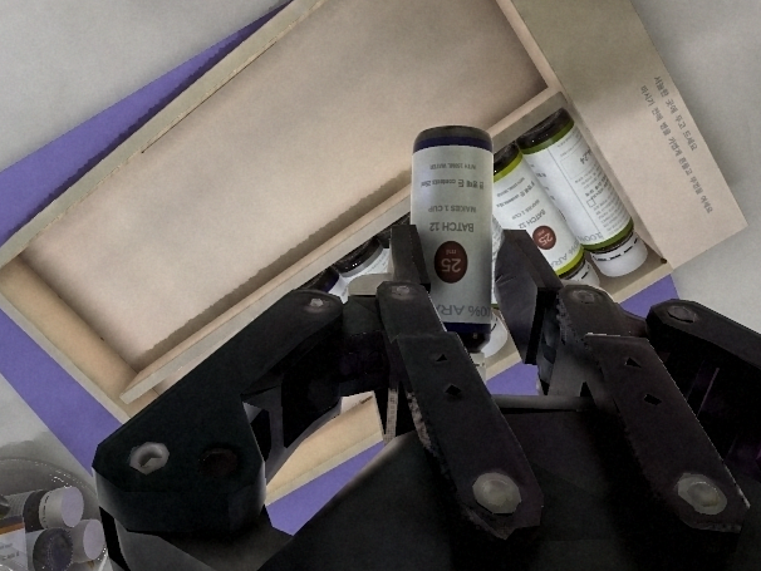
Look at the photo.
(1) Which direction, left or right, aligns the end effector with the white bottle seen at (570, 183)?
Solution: For the white bottle seen at (570, 183), it's right.
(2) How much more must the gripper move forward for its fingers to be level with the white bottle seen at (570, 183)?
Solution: That'd be 0.076 meters.
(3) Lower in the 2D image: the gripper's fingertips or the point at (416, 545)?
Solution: In the 2D image, the point at (416, 545) appears lower than the gripper's fingertips.
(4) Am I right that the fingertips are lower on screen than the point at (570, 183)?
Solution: Yes.
